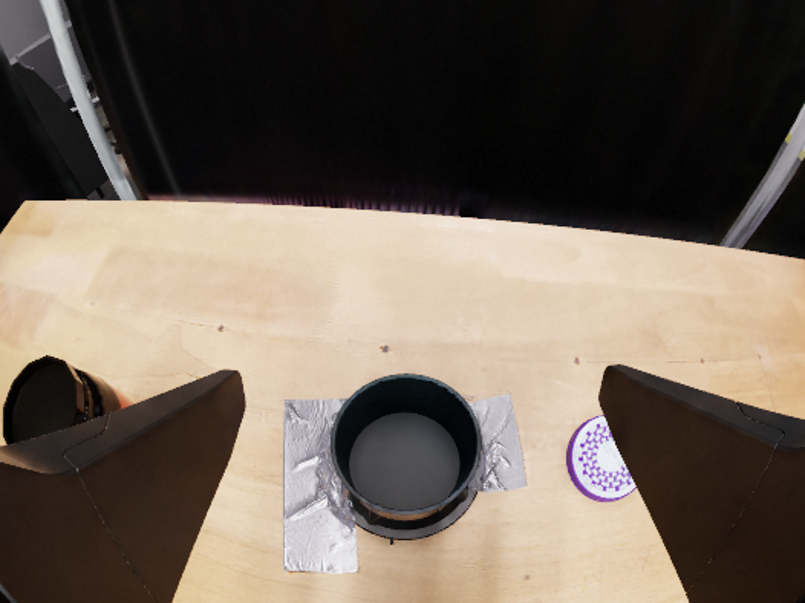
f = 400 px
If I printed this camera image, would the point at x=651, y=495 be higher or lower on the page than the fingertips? Lower
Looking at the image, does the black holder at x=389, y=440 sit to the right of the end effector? No
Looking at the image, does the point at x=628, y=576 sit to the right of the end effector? Yes
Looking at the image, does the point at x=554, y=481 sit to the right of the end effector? Yes
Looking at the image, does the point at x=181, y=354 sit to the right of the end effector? No
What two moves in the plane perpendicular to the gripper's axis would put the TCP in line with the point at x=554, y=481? Right: 4.0 inches / down: 5.9 inches
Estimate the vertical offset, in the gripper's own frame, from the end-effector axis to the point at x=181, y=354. Down: 3.5 inches
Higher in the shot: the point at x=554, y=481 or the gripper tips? The gripper tips
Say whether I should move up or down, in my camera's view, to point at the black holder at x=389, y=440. down
